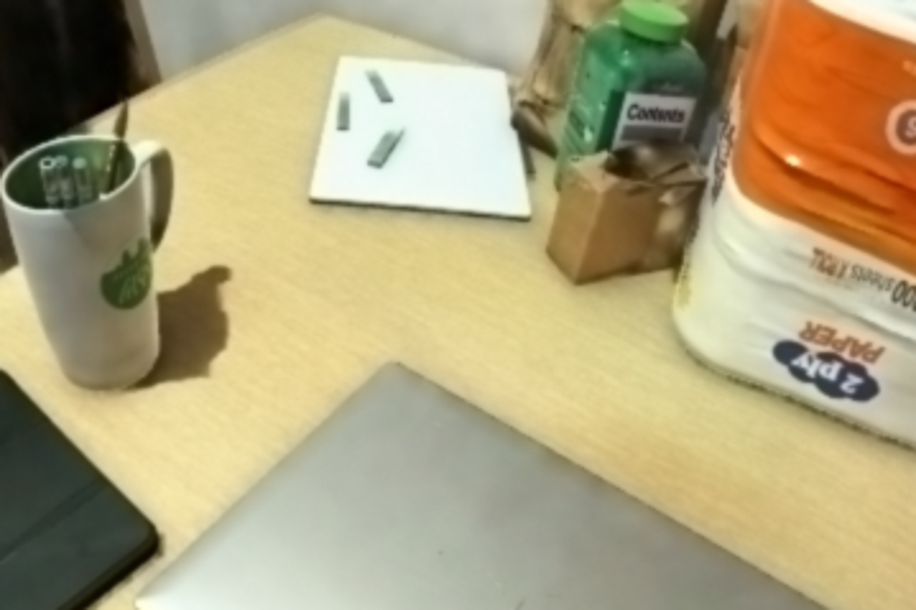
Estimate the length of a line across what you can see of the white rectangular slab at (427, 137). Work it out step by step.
True size: about 19.6 cm
Edge pixels: (324, 129), (527, 146)
Size in pixels = sqrt((527 - 324)^2 + (146 - 129)^2) = 204 px
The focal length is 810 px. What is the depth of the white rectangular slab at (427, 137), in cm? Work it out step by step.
Depth = focal length * true size / size in pixels = 810 * 19.6 / 204 = 77.8 cm
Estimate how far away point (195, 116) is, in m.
0.77
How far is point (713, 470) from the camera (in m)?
0.50
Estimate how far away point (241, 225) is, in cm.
64.6
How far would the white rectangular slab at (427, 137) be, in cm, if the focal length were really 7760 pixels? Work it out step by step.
Depth = focal length * true size / size in pixels = 7760 * 19.6 / 204 = 745.6 cm
